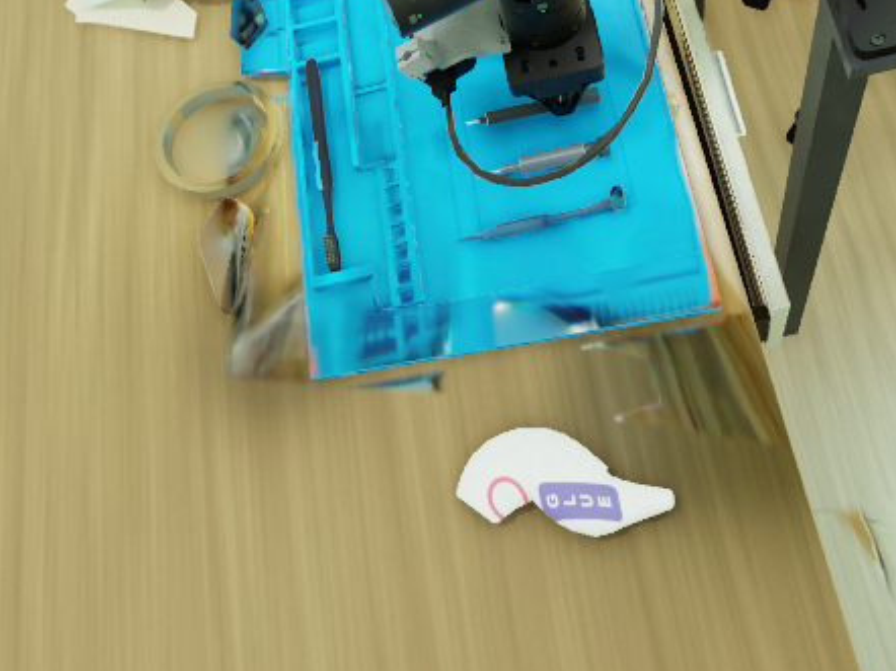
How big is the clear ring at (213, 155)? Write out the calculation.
True size ≈ 10.9 cm
Opposite edges: (172, 186), (265, 93)
Size in pixels = sqrt((265 - 172)^2 + (186 - 93)^2) = 132 px
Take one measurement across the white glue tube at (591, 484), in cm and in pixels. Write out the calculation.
True size ≈ 13.7 cm
Opposite edges: (464, 467), (664, 495)
Size in pixels = sqrt((664 - 464)^2 + (495 - 467)^2) = 202 px
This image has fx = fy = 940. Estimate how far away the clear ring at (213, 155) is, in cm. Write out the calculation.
Distance = focal length * true size / size in pixels = 940 * 10.9 / 132 = 77.6 cm
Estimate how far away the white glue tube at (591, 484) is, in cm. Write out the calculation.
Distance = focal length * true size / size in pixels = 940 * 13.7 / 202 = 63.8 cm
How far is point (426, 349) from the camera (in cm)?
69.0
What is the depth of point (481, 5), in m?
0.644
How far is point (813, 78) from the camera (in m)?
0.874
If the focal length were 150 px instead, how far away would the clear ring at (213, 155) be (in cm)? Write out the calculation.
Distance = focal length * true size / size in pixels = 150 * 10.9 / 132 = 12.4 cm
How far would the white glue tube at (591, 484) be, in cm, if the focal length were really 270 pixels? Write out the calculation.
Distance = focal length * true size / size in pixels = 270 * 13.7 / 202 = 18.3 cm
